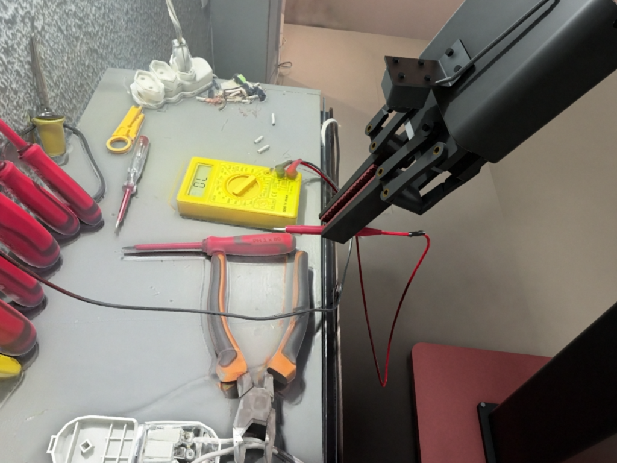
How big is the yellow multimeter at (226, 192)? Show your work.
Real size ≈ 12.6 cm
Endpoints: (178, 191), (299, 194)
Size in pixels = √((299 − 178)² + (194 − 191)²) = 121 px
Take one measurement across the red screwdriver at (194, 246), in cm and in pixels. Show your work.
Real size ≈ 15.8 cm
Endpoints: (131, 249), (296, 243)
Size in pixels = √((296 − 131)² + (249 − 243)²) = 165 px
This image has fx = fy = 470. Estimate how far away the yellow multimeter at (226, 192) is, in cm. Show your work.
Depth = focal length × real size / size in pixels = 470 × 12.6 / 121 = 48.9 cm
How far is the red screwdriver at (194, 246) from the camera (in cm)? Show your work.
Depth = focal length × real size / size in pixels = 470 × 15.8 / 165 = 45.0 cm
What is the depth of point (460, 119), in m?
0.26
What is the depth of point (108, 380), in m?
0.38
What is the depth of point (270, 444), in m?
0.34
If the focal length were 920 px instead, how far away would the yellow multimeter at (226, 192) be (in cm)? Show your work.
Depth = focal length × real size / size in pixels = 920 × 12.6 / 121 = 95.8 cm
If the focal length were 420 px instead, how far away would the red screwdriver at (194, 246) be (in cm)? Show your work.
Depth = focal length × real size / size in pixels = 420 × 15.8 / 165 = 40.2 cm
